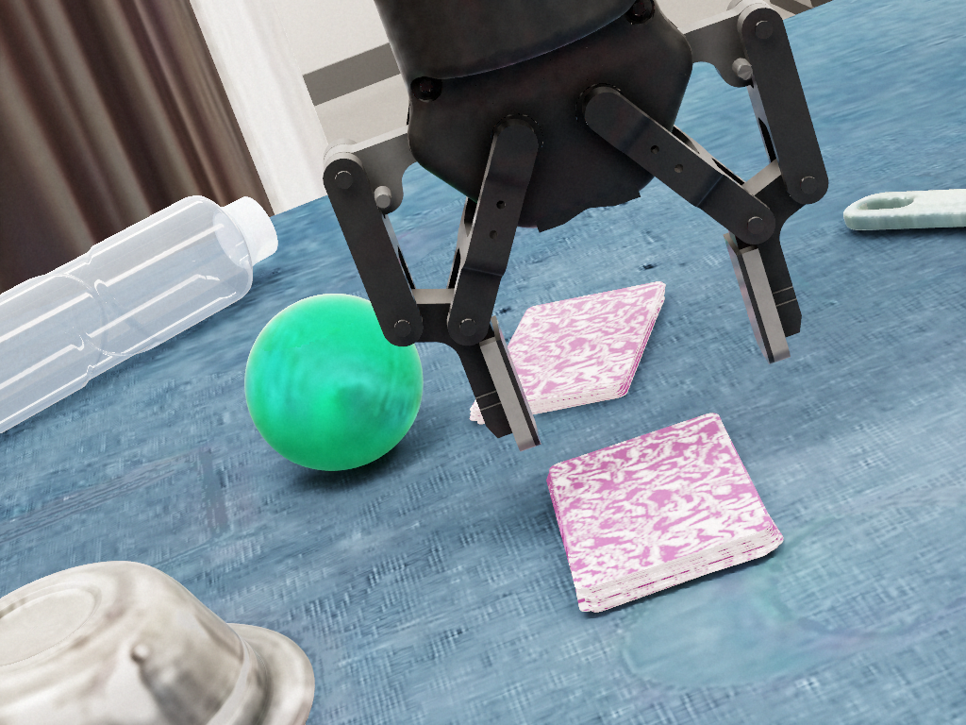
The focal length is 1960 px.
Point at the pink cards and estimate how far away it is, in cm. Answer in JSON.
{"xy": [699, 494], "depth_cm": 58.4}
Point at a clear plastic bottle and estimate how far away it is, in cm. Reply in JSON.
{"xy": [174, 282], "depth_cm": 90.5}
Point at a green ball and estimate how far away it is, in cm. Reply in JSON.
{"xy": [332, 416], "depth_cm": 67.9}
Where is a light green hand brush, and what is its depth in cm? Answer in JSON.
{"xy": [894, 216], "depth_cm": 74.2}
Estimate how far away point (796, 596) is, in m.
0.532
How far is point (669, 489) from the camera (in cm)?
59.3
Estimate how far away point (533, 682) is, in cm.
53.7
